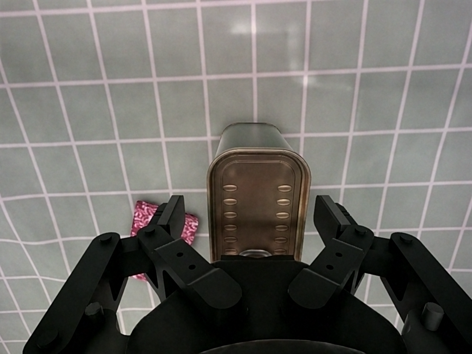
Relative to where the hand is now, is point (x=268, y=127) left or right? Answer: right
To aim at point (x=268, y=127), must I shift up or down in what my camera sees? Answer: up
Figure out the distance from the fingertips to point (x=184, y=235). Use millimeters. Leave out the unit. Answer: 96
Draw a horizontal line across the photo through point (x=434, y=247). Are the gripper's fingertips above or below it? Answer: above
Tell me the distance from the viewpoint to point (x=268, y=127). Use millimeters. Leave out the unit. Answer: 190
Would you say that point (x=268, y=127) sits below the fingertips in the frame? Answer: no
